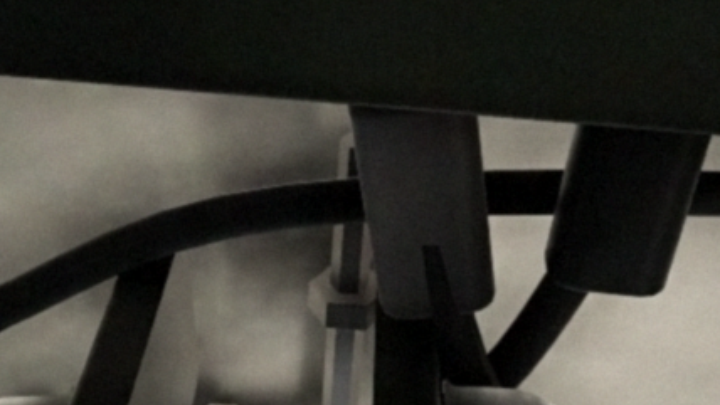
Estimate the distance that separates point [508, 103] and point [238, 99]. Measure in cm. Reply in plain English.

That's roughly 5.3 centimetres.

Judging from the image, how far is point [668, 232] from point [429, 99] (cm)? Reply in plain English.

They're about 3.1 centimetres apart.

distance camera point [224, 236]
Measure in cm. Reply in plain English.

Close to 12.5 centimetres.

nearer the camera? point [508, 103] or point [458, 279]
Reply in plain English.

The nearer one is point [508, 103].

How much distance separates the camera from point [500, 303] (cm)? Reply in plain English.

The depth is 15.0 centimetres.

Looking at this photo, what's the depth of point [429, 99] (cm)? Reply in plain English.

9.1 centimetres from the camera.

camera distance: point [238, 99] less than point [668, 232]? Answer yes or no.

No.

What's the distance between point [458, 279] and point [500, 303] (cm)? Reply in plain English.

Just about 4.1 centimetres.

